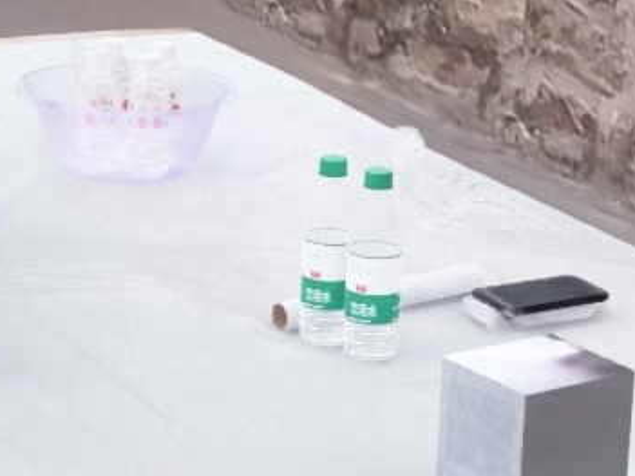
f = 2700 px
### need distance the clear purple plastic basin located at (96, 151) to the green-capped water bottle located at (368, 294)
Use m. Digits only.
0.77

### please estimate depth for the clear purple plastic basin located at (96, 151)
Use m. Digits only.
3.75

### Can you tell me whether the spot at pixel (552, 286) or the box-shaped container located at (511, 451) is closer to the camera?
box-shaped container located at (511, 451)

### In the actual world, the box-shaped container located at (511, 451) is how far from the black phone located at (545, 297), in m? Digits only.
0.74

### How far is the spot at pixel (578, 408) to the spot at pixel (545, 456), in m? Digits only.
0.06

